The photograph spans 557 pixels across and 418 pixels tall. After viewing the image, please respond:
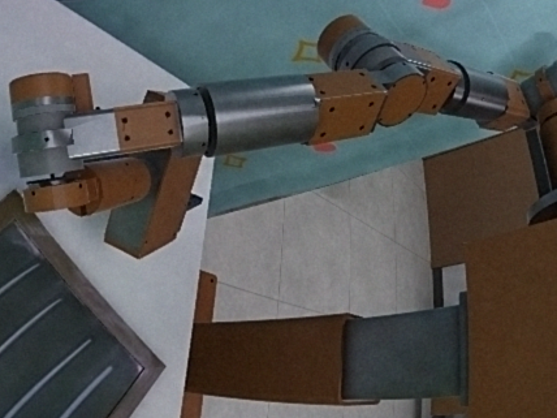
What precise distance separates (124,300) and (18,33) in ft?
1.233

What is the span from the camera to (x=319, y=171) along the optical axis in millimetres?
1104

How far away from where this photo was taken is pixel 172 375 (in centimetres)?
61.2

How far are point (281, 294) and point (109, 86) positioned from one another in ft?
5.050

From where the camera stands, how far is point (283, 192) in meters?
1.205

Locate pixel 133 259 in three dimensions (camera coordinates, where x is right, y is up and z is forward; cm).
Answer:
(-18.9, -7.0, 60.0)

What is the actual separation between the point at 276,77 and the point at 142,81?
387mm

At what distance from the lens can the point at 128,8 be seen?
63.5 centimetres

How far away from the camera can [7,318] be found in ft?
1.440

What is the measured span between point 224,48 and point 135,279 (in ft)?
1.255

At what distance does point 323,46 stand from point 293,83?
0.134m

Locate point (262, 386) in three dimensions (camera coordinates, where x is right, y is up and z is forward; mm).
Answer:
(-19, -287, 726)

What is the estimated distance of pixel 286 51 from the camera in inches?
28.32

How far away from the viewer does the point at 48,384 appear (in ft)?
1.514

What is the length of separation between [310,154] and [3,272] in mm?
699

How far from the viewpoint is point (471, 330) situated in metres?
0.542

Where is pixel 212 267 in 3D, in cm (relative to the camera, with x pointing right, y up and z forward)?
(-24.1, -22.1, 174.1)

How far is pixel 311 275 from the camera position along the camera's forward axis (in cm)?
224.0
